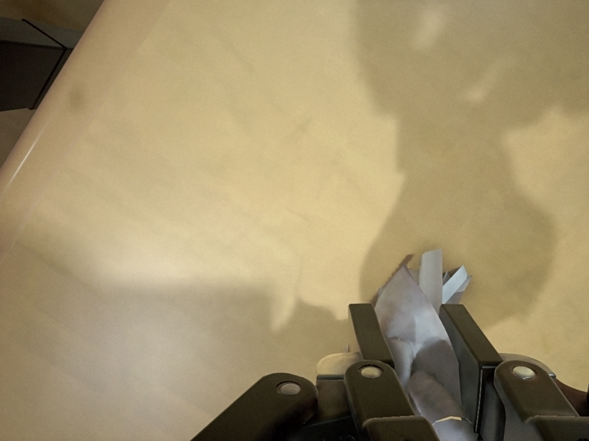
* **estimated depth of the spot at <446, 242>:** 9.7 inches.
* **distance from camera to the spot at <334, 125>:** 9.1 inches.
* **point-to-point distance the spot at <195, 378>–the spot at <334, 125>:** 5.4 inches.
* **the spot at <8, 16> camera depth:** 36.9 inches.
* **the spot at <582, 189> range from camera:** 9.5 inches.
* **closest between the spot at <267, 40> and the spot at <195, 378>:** The spot at <267, 40>.
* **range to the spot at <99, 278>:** 9.8 inches.
